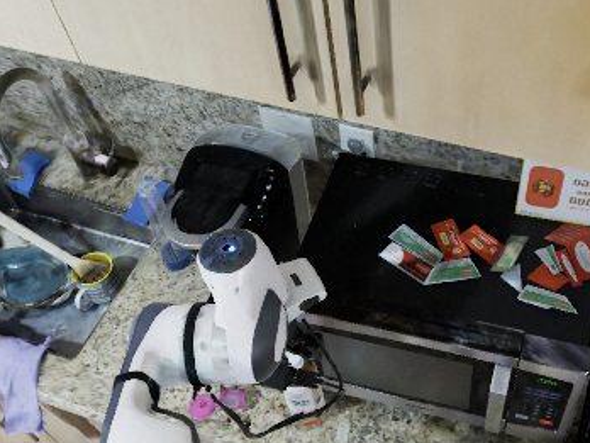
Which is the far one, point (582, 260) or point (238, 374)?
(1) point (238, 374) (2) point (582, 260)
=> 2
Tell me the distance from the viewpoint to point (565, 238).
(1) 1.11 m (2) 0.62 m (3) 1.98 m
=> 1
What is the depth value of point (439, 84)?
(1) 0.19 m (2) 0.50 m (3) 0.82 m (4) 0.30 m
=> 3
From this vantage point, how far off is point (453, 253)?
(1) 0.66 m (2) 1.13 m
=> 2
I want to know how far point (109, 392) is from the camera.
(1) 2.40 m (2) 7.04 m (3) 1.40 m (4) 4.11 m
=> 3
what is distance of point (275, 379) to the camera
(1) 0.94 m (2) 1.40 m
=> 1
